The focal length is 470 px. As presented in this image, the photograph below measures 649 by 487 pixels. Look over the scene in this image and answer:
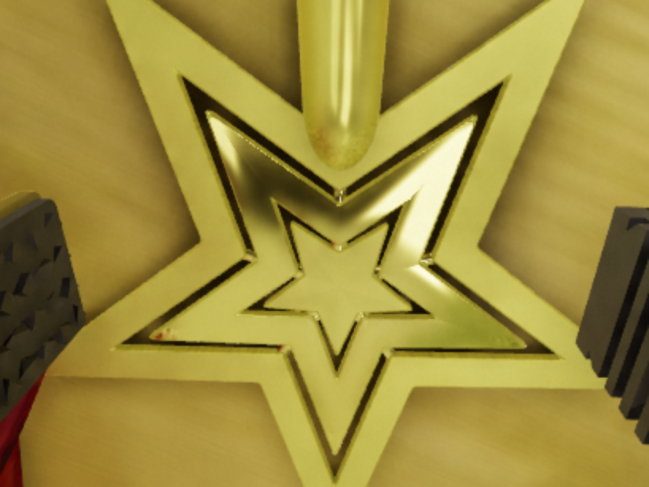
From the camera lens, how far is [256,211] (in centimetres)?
10.3

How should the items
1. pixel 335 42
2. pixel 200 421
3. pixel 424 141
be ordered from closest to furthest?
pixel 335 42
pixel 424 141
pixel 200 421

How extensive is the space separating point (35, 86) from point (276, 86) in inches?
2.14

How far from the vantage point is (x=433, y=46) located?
0.10 m

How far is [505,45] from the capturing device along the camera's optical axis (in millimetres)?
90

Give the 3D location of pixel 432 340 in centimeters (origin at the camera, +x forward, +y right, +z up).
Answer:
(11.0, 2.6, -2.3)

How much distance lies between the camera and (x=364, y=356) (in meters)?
0.11

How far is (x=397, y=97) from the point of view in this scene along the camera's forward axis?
10.3cm

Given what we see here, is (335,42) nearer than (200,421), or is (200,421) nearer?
(335,42)

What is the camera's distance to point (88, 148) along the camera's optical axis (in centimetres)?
11.0

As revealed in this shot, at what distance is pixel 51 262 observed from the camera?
6.8 cm

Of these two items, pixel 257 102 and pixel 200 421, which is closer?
pixel 257 102

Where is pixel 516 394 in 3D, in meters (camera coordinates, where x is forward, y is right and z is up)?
(0.120, 0.049, -0.039)

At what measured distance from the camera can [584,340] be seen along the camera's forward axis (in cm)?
7.3

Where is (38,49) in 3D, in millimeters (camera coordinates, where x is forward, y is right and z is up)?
(105, -63, 43)

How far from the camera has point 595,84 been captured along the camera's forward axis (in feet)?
0.33

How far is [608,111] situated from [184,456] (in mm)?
136

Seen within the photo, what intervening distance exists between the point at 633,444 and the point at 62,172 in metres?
0.16

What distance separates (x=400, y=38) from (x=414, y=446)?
0.10m

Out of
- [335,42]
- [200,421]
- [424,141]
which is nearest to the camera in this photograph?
[335,42]

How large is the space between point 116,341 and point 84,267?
0.066 feet

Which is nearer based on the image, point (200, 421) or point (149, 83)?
point (149, 83)

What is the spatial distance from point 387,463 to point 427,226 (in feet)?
0.22
